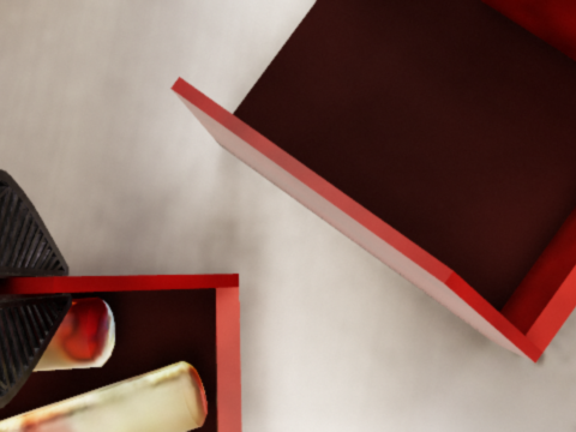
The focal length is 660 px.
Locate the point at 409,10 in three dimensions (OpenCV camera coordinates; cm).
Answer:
(4.4, -7.4, 23.9)

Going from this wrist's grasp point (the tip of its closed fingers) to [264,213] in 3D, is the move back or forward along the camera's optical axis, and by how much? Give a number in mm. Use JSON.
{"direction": "forward", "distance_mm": 55}

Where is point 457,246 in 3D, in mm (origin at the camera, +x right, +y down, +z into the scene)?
(59, 11, 229)

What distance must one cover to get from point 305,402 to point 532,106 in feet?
0.435

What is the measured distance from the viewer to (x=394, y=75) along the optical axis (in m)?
0.237

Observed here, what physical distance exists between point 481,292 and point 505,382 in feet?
0.116

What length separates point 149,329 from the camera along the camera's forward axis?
0.220 metres

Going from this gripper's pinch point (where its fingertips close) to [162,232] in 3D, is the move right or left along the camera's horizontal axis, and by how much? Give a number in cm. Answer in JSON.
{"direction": "right", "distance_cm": 2.9}

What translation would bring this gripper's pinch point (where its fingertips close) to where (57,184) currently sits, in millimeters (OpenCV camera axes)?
(-13, -33, 63)

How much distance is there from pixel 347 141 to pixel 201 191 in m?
0.059

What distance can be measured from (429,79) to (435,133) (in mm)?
20

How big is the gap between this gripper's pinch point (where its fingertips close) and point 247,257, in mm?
82

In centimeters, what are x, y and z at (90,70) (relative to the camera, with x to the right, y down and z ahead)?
(-7.8, -5.8, 25.9)

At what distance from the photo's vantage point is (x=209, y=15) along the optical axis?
257mm

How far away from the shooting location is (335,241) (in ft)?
0.801

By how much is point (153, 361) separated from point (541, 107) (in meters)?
0.160

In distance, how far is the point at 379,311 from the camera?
0.240 meters

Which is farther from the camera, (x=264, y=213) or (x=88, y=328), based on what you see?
(x=264, y=213)

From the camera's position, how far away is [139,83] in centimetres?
25.7

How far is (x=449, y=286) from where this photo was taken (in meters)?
0.168

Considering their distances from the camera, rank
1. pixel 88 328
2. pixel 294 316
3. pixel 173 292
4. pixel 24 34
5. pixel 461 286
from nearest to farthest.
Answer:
pixel 461 286, pixel 88 328, pixel 173 292, pixel 294 316, pixel 24 34

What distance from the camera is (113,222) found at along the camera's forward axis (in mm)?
252

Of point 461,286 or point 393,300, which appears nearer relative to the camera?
point 461,286

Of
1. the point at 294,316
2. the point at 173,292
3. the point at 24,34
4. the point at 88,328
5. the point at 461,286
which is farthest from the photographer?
the point at 24,34

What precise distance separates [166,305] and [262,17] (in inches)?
4.60

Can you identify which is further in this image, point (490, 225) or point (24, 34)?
point (24, 34)

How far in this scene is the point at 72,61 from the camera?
0.853 feet
